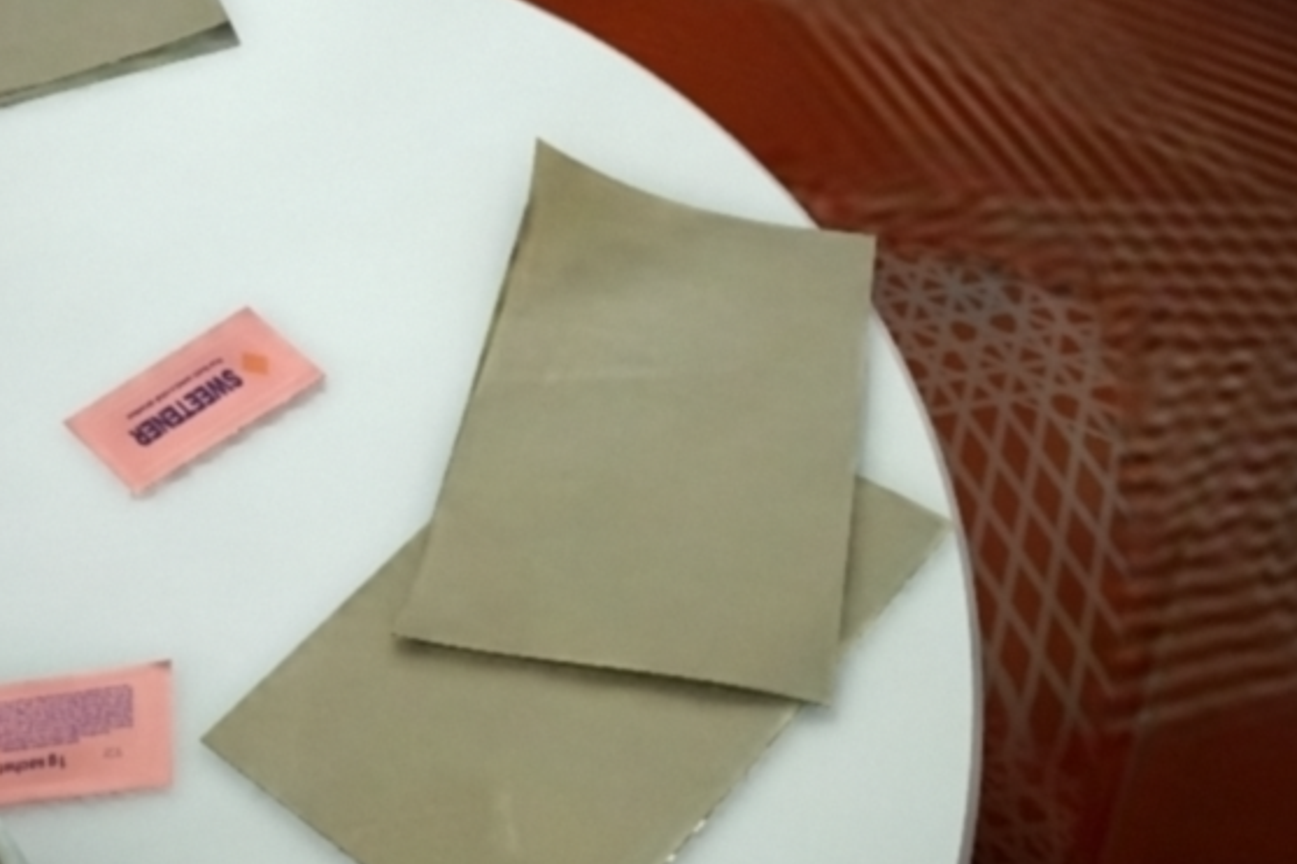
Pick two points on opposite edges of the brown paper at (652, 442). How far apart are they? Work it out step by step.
True size ~ 10.7 cm
Opposite edges: (470, 389), (851, 501)
Size in pixels = sqrt((851 - 470)**2 + (501 - 389)**2) = 397 px
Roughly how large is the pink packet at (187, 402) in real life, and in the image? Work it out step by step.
True size ~ 6.2 cm
Opposite edges: (99, 458), (287, 340)
Size in pixels = sqrt((287 - 99)**2 + (458 - 340)**2) = 222 px
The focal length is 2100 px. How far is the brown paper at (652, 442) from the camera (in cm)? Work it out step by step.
Depth = focal length * true size / size in pixels = 2100 * 10.7 / 397 = 56.6 cm
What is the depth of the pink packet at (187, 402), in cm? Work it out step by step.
Depth = focal length * true size / size in pixels = 2100 * 6.2 / 222 = 58.6 cm
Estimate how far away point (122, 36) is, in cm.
67.6
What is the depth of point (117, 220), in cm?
62.2
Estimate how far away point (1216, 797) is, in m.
0.796
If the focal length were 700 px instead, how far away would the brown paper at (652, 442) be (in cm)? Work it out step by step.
Depth = focal length * true size / size in pixels = 700 * 10.7 / 397 = 18.9 cm
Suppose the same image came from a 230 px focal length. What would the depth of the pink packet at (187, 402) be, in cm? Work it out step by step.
Depth = focal length * true size / size in pixels = 230 * 6.2 / 222 = 6.4 cm
